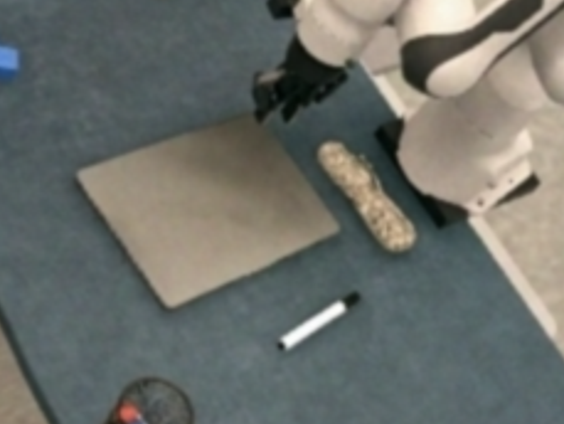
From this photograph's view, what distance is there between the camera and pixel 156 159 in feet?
6.234

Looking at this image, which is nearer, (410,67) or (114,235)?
(410,67)

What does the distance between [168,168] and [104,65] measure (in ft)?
0.601

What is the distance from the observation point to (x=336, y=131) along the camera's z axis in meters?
2.084

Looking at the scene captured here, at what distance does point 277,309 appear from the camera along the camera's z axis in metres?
1.868

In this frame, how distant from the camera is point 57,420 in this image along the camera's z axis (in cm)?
165.9

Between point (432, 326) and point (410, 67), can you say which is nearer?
point (410, 67)

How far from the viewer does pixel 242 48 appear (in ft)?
6.883

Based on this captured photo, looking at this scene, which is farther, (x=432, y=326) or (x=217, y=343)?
(x=432, y=326)

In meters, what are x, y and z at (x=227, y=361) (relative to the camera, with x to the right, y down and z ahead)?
(-0.066, 0.181, 1.794)

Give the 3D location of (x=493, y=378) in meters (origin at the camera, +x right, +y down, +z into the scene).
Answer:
(0.281, 0.220, 1.954)

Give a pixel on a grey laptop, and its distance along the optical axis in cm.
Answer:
(210,183), 191.5 cm

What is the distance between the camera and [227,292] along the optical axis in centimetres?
185.1

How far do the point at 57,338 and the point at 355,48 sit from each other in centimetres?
48.8

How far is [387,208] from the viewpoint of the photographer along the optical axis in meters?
1.998

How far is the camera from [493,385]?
6.389ft

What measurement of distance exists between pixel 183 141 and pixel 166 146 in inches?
1.11

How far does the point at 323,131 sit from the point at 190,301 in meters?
0.384
